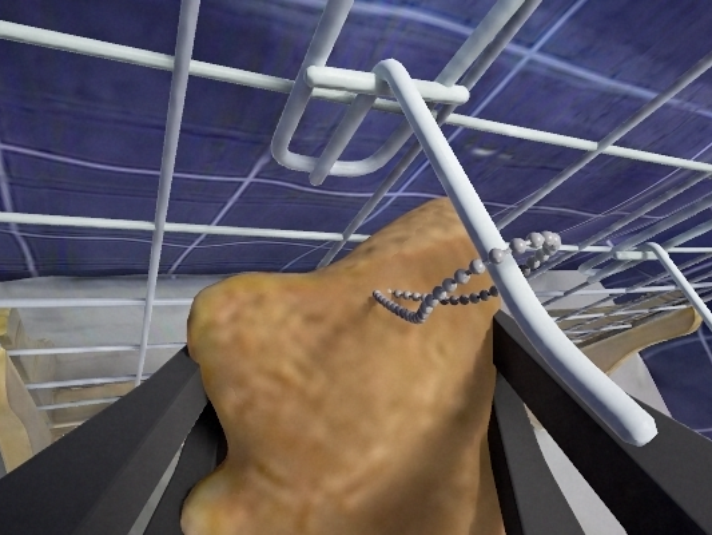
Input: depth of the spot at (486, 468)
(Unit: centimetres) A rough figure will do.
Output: About 10 centimetres
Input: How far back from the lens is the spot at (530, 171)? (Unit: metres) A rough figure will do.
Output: About 0.30 metres
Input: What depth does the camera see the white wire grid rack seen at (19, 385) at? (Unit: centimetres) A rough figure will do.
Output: About 18 centimetres
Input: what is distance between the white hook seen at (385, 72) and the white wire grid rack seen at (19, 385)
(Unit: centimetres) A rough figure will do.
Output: About 19 centimetres
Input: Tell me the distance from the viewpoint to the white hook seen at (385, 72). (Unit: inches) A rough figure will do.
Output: About 3 inches
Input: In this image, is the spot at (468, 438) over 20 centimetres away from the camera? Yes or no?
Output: No
